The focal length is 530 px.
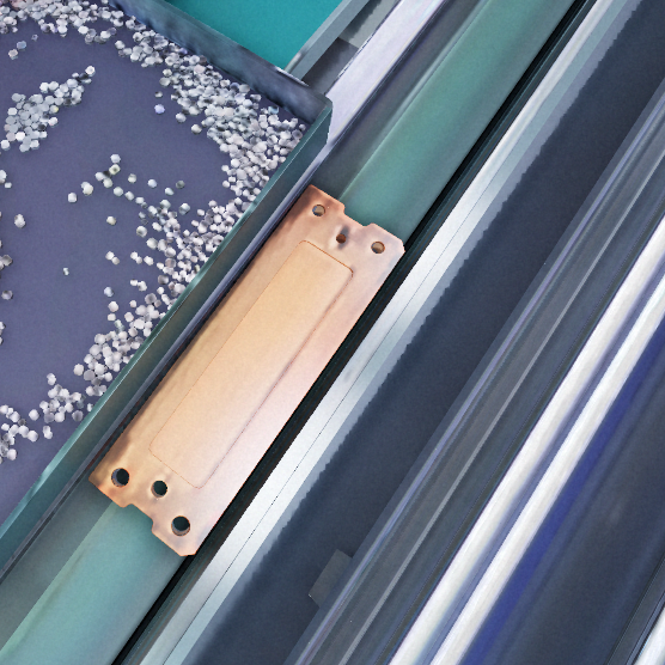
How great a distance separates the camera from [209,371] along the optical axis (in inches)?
8.80

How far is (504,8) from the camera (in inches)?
12.60

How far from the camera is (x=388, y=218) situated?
275 mm

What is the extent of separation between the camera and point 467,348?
0.494 meters

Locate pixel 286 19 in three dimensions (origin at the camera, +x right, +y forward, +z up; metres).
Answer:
(-0.031, 0.283, 0.167)

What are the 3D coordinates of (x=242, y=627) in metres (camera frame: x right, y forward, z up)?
(-0.076, 0.394, -0.220)

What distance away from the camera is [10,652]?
188 mm

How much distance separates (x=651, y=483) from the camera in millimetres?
290

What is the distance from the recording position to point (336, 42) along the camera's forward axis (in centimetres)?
53.7

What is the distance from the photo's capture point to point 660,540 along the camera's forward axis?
0.285 metres

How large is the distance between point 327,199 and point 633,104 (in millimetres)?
451
